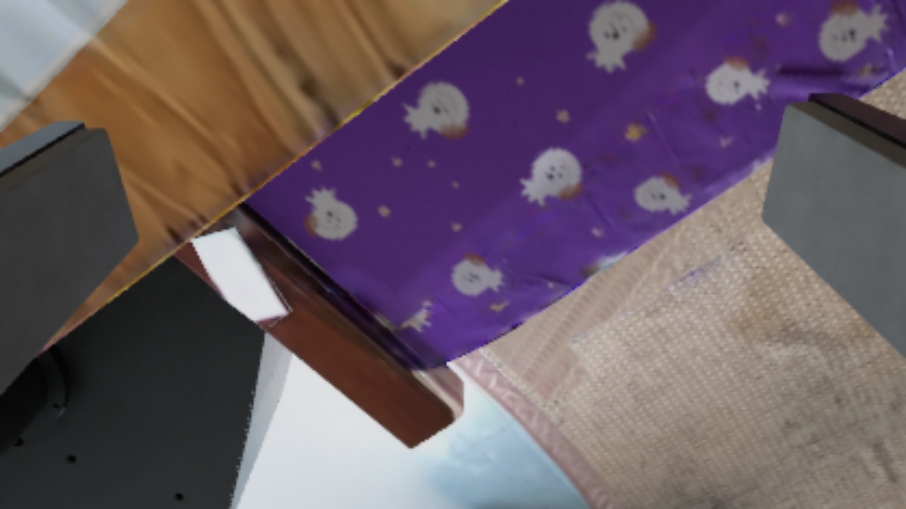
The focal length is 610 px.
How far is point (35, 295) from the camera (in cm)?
6.7
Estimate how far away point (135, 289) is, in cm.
59.8
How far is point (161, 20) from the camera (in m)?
0.136
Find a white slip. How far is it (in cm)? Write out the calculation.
Location: (248, 282)
Opposite edges: (208, 234), (270, 324)
Span in the image = sqrt((270 - 208)^2 + (324 - 234)^2) = 109 px
Real span ≈ 9.6 cm
Distance from the camera = focal length * real span / span in the image = 610 * 9.6 / 109 = 53.7 cm
